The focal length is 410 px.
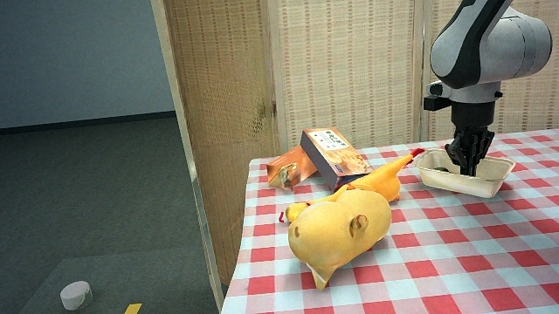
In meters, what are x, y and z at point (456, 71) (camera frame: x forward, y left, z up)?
(0.618, -0.267, 0.130)

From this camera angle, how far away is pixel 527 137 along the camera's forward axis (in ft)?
3.532

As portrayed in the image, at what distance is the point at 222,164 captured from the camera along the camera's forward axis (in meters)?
1.483

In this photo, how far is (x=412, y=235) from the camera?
705mm

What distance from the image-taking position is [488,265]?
23.85 inches

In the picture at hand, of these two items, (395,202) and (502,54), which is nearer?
(502,54)

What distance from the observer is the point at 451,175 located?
81.1cm

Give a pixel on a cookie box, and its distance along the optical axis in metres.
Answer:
(350, 168), 0.863 metres

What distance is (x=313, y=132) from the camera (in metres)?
0.973

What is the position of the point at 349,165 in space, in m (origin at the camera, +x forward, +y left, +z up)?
(0.874, -0.150, -0.018)

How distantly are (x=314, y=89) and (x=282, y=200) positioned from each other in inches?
17.79

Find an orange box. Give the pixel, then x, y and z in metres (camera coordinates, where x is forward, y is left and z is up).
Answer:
(290, 174), at (0.920, -0.025, -0.040)

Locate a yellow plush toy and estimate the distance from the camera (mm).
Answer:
(318,239), 571 mm

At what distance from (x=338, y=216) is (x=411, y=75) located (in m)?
0.817

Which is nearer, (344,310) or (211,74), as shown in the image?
(344,310)

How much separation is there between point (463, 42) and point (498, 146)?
540mm

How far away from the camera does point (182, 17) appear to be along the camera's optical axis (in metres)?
1.379

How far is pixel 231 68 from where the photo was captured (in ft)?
4.205

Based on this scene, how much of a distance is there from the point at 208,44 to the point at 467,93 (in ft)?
2.810
